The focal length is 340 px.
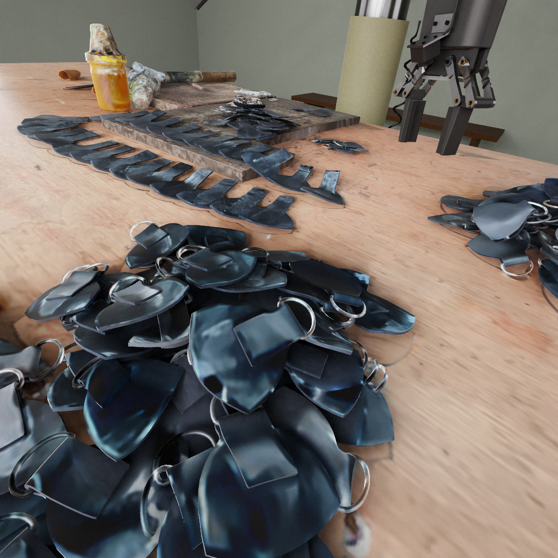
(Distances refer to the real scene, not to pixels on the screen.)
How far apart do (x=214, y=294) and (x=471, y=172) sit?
49.0 centimetres

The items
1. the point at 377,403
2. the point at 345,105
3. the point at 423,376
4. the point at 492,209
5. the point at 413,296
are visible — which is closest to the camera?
the point at 377,403

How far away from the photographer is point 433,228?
35.6 cm

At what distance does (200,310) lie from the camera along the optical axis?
161mm

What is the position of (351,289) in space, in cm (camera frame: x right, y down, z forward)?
(5.0, 0.7, 23.3)

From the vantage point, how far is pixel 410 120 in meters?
0.47

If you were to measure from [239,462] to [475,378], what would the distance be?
0.15m

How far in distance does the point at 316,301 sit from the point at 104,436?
5.07 inches

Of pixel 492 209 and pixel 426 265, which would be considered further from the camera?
pixel 492 209

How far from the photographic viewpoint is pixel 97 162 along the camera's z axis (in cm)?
42.0

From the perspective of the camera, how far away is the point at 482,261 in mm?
310

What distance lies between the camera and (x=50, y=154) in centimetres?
44.2

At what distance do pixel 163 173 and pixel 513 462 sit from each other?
0.41 meters

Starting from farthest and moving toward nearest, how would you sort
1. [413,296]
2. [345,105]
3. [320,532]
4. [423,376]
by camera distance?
[345,105], [413,296], [423,376], [320,532]

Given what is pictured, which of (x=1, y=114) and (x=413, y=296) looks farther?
(x=1, y=114)

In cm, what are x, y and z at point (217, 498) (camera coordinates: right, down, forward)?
(-2.1, 7.6, 11.6)

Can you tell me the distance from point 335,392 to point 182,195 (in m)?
0.28

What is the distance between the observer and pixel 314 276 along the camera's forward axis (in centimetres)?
22.8

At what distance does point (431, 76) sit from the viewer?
0.42 m

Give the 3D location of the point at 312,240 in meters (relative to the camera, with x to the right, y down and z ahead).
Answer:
(0.031, -0.036, 0.316)

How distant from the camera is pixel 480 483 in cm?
15.2

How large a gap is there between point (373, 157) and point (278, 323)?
466mm

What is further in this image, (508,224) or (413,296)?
(508,224)
